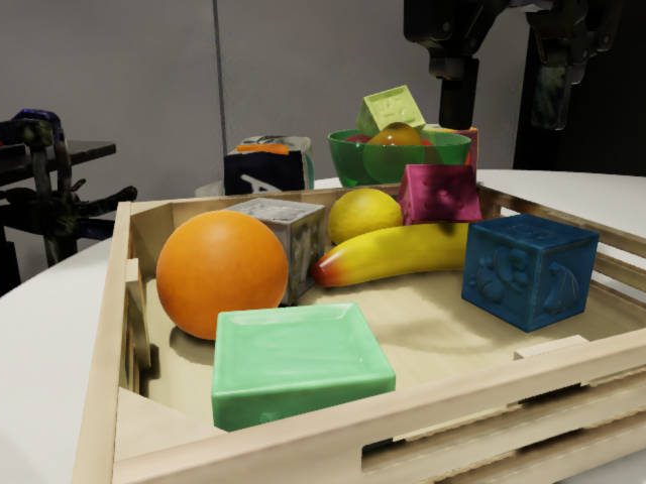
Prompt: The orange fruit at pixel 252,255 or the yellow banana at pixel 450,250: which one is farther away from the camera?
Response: The yellow banana, I'd say.

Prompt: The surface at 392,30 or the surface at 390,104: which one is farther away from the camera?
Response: The surface at 392,30, I'd say.

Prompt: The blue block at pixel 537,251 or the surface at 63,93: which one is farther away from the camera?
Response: The surface at 63,93, I'd say.

